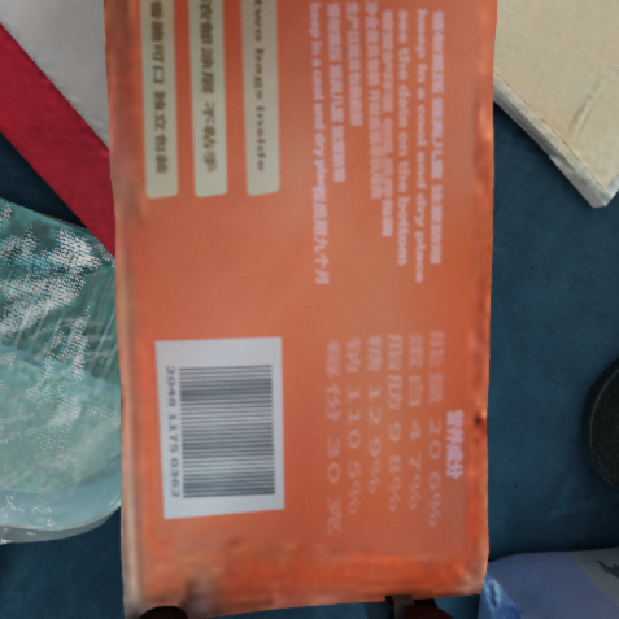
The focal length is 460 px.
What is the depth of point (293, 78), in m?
0.101
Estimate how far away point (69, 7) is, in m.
0.191
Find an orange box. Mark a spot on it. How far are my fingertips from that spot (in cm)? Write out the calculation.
Where the fingertips would meet: pixel (291, 561), depth ≈ 14.4 cm
Orange box: pixel (293, 479), depth ≈ 11.0 cm
Ahead = object depth - fingertip depth = 11.0 - 14.4 = -3.4 cm
Right of the fingertips ≈ 0.0 cm
Down from the fingertips ≈ -3.9 cm
Total distance = √(ahead² + right² + down²) = √((-3.4)² + 0.0² + (-3.9)²) = 5.2 cm
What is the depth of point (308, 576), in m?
0.112
